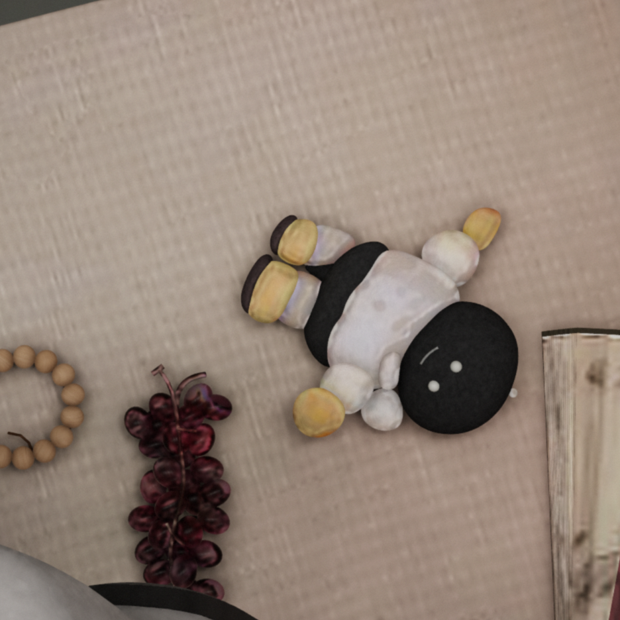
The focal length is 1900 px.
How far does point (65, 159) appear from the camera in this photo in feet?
4.00

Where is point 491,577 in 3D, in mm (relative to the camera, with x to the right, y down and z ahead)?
(114, 168, 1190)

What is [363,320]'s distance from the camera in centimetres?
116.0

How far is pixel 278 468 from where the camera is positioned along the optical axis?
119.7 cm

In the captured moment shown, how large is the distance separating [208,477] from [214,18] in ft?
0.97

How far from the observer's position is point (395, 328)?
1157mm

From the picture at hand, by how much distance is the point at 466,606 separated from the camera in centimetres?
118.8

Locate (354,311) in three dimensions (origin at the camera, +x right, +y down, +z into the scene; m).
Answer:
(0.027, 0.001, 1.164)

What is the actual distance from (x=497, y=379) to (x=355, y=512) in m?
0.13

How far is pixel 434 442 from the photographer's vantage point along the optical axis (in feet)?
3.93

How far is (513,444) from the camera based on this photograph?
1199mm

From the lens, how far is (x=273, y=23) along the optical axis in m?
1.23

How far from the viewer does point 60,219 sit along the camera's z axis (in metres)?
1.21

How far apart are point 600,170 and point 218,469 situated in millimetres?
310

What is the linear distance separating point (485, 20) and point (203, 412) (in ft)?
1.02

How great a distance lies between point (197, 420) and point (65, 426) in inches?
3.28

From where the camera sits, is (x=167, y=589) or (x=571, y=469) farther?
(x=571, y=469)

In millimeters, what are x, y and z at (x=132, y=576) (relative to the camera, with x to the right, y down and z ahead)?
(-111, 167, 1189)

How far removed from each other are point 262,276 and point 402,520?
17.7 cm

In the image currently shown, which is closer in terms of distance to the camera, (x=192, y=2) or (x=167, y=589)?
(x=167, y=589)
